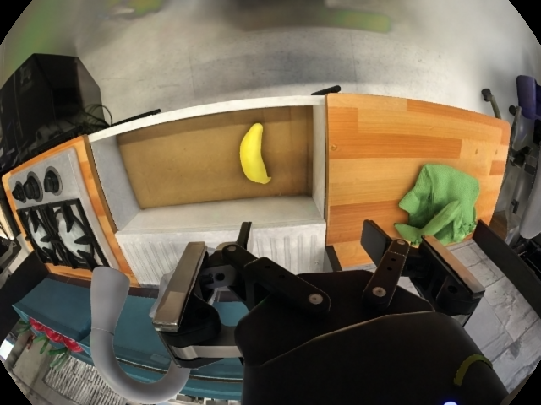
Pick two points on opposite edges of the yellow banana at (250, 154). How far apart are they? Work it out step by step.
Real span ≈ 3.1 cm
Opposite edges: (240, 157), (261, 153)
Span in pixels = √((261 − 240)² + (157 − 153)²) = 21 px
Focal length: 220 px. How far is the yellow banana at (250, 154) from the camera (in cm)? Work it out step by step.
Depth = focal length × real span / span in pixels = 220 × 3.1 / 21 = 32.5 cm
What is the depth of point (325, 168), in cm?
25.7
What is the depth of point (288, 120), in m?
0.296
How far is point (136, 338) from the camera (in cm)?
19.6
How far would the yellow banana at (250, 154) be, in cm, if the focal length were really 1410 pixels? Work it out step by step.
Depth = focal length × real span / span in pixels = 1410 × 3.1 / 21 = 208.1 cm
